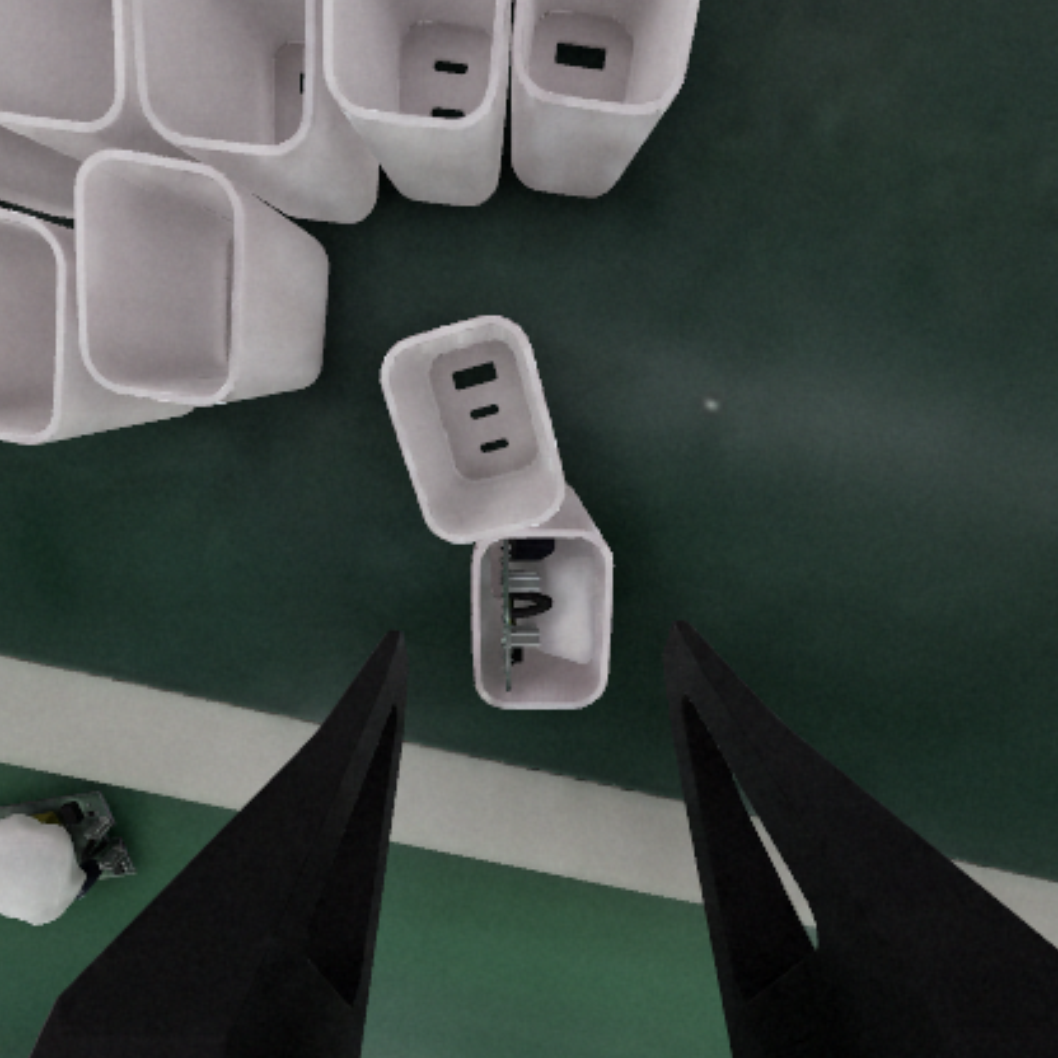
Check whether the width of the white housing at 512,497 is under 6 cm.
yes
Guess how far the white housing at 512,497 is from the lens. Give it in cm.
13.8
What is the distance between the camera and the circuit board at 535,609? Give it in cm.
12.8
